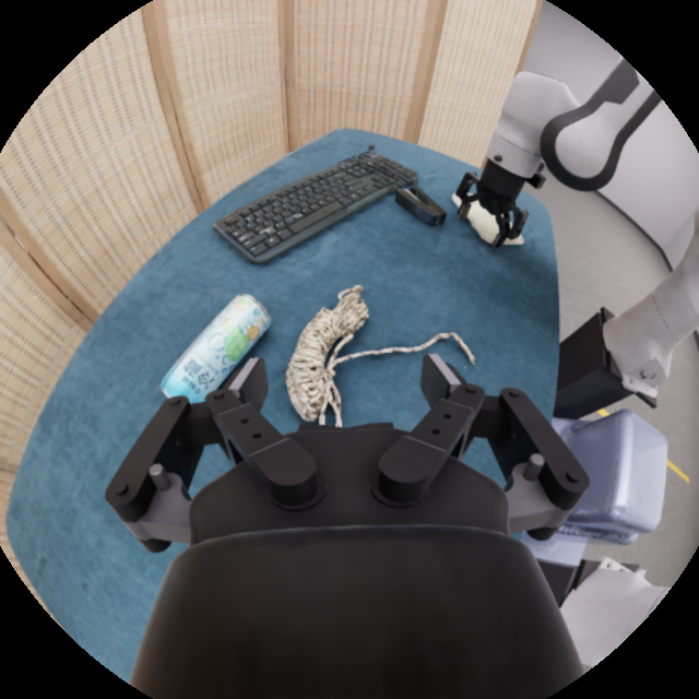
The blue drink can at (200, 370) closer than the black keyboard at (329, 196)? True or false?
true
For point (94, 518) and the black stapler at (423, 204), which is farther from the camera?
the black stapler at (423, 204)
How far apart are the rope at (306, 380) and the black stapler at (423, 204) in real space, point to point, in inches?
15.6 in
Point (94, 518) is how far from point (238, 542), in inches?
16.5 in
